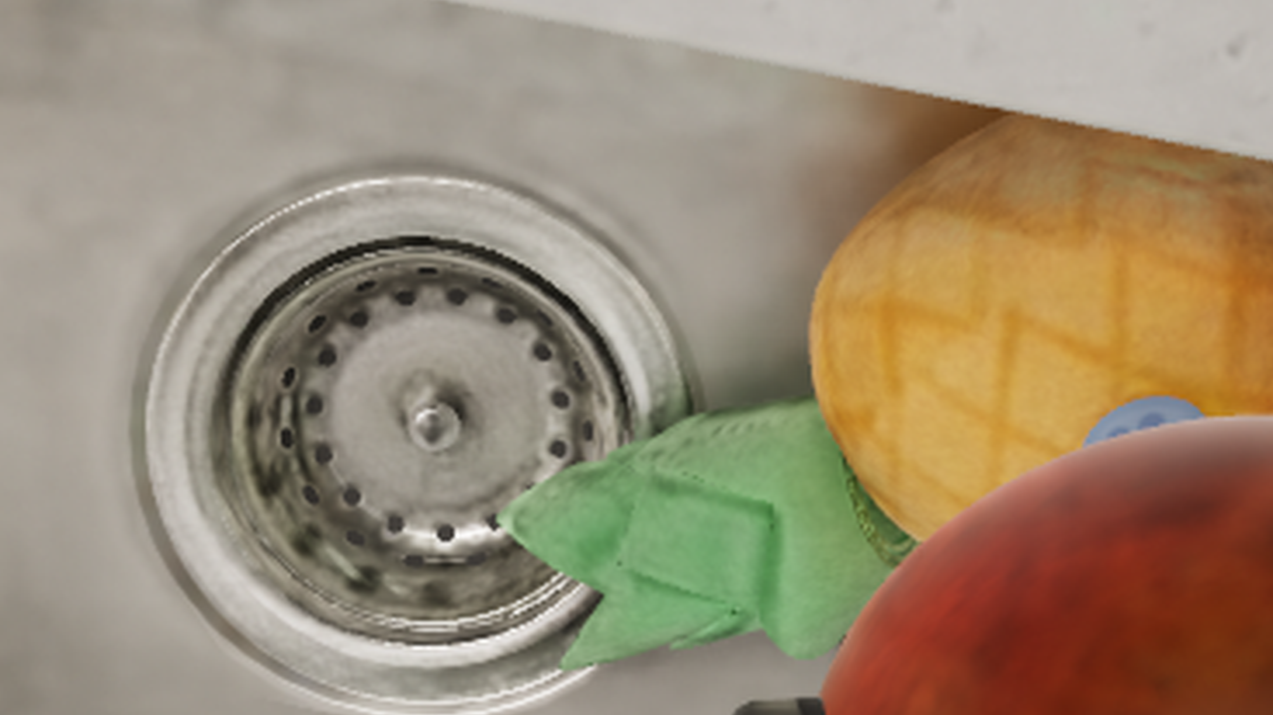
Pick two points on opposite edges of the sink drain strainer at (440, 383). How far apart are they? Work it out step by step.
Real span: about 8.2 cm
Edge pixels: (337, 606), (497, 261)
Span in pixels = sqrt((497 - 337)^2 + (606 - 261)^2) = 380 px
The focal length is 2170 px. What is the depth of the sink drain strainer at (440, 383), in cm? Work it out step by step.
Depth = focal length * real span / span in pixels = 2170 * 8.2 / 380 = 46.8 cm
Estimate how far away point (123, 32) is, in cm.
41.8
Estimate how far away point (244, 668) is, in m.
0.450
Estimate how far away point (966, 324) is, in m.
0.362
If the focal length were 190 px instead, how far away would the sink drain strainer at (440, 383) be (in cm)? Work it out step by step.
Depth = focal length * real span / span in pixels = 190 * 8.2 / 380 = 4.1 cm
